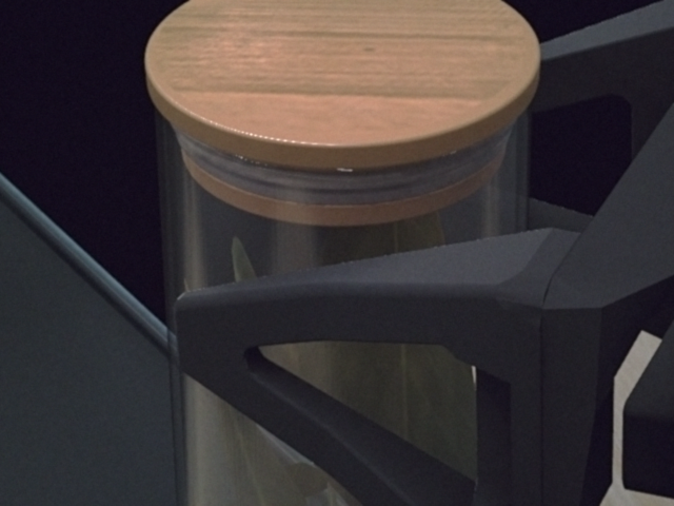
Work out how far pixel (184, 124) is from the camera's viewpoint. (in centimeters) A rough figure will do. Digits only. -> 44
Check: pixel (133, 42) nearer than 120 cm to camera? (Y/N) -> N
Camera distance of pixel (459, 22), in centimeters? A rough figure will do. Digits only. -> 46
